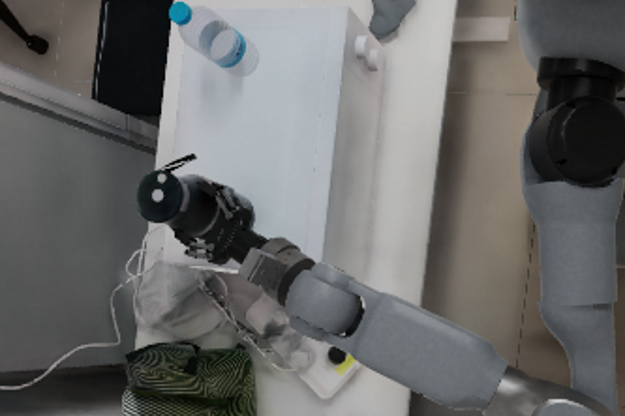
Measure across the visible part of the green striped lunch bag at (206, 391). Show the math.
Actual span ≈ 26.8 cm
Edges: (122, 404), (256, 384)
Apparent span = sqrt((256 - 122)^2 + (404 - 384)^2) = 135 px
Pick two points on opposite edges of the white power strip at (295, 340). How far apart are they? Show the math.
Actual span ≈ 24.5 cm
Edges: (253, 304), (344, 383)
Apparent span = sqrt((344 - 253)^2 + (383 - 304)^2) = 121 px
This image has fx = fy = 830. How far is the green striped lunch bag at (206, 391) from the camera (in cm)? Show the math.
Depth = focal length * actual span / apparent span = 830 * 26.8 / 135 = 164.8 cm
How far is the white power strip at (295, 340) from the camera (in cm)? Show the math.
Depth = focal length * actual span / apparent span = 830 * 24.5 / 121 = 168.1 cm
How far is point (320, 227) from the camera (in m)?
1.388
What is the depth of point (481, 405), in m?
1.029
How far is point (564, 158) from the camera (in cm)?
94.2
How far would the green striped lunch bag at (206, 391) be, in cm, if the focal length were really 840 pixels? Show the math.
Depth = focal length * actual span / apparent span = 840 * 26.8 / 135 = 166.8 cm
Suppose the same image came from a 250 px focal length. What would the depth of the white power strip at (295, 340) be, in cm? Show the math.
Depth = focal length * actual span / apparent span = 250 * 24.5 / 121 = 50.6 cm
